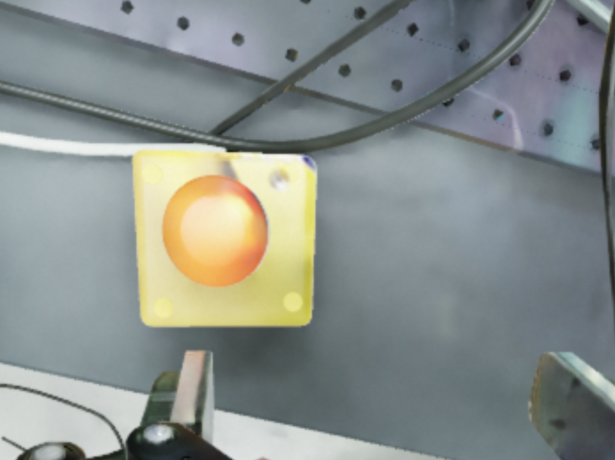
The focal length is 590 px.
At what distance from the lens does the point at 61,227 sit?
28.5 cm

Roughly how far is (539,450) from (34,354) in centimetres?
27.2

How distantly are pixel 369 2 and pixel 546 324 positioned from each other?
0.181 meters

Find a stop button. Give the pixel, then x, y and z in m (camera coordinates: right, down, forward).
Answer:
(245,262), at (-0.022, 0.013, 0.208)

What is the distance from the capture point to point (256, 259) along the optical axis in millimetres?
210

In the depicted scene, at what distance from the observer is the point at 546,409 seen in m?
0.148

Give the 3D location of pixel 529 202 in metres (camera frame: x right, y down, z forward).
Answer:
(0.111, -0.010, 0.313)

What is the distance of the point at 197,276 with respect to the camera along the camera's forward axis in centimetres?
20.8

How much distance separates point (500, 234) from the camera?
31.1 centimetres

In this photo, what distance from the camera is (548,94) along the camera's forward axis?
303mm

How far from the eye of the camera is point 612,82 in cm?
18.8

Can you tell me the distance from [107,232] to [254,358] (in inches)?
3.79

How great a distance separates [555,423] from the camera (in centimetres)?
14.3

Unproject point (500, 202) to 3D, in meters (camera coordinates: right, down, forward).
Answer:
(0.096, -0.011, 0.311)

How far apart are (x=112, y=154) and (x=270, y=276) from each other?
0.101 metres
